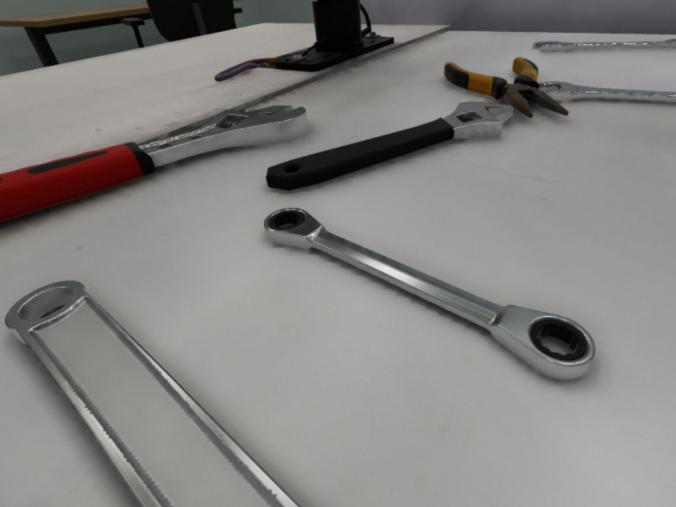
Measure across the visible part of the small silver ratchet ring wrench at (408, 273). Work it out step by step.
Actual span ≈ 14.1 cm
Edge pixels: (278, 210), (591, 363)
Span in the image = √((591 - 278)² + (363 - 210)²) = 348 px
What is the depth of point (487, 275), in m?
0.150
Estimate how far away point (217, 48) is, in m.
0.636
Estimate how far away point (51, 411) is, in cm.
11.3
